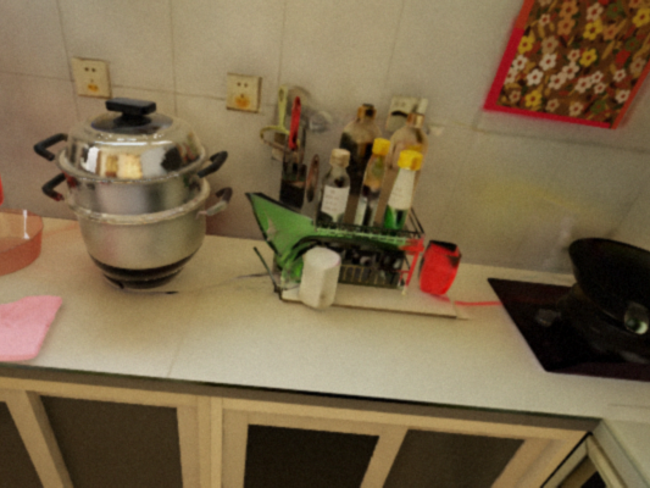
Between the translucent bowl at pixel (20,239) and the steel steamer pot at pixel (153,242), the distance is 48.8 cm.
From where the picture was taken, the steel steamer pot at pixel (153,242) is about 77.8 cm away.
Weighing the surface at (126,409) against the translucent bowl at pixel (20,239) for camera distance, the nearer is the surface at (126,409).
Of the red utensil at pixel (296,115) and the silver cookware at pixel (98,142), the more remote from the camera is the red utensil.
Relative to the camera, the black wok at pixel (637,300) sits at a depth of 104.0 cm.
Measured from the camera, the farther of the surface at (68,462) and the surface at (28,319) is the surface at (68,462).
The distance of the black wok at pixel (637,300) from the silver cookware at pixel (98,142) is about 130.6 cm.
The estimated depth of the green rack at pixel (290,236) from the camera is 91.5 cm.
